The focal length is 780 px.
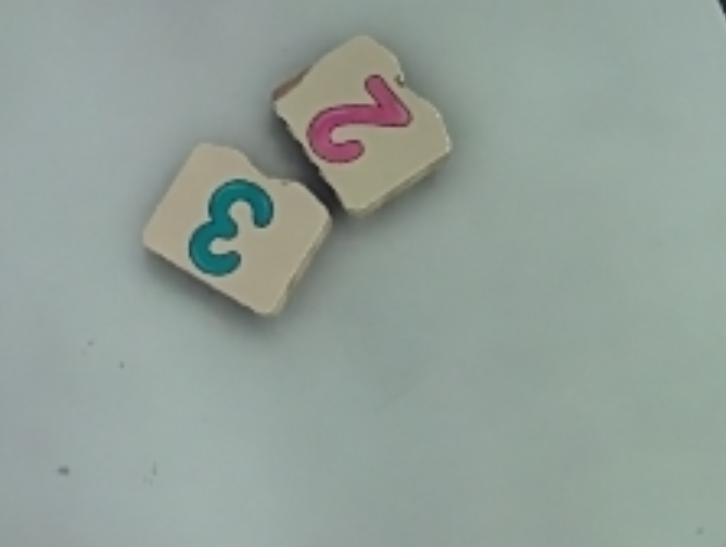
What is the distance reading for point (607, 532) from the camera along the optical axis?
0.495ft

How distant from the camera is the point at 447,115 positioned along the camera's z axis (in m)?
0.173

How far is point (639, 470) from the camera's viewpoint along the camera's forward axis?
15.3cm

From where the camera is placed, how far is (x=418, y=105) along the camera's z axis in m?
0.167

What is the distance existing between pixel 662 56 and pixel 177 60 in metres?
0.116

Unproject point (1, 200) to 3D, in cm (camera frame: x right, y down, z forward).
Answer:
(-9.1, -2.1, 18.2)

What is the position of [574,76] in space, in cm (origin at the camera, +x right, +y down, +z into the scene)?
(4.8, -4.6, 17.1)

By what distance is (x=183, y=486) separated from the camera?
0.163 meters

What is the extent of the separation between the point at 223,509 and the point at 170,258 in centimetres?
5.5

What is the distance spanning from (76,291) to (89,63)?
59 mm

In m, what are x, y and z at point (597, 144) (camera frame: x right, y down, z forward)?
(0.052, -0.030, 0.168)

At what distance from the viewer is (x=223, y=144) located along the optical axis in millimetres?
177

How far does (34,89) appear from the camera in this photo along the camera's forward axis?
0.612 ft

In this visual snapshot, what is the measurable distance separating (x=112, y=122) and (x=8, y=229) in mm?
37

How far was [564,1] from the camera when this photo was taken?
0.176 m

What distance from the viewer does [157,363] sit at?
169mm
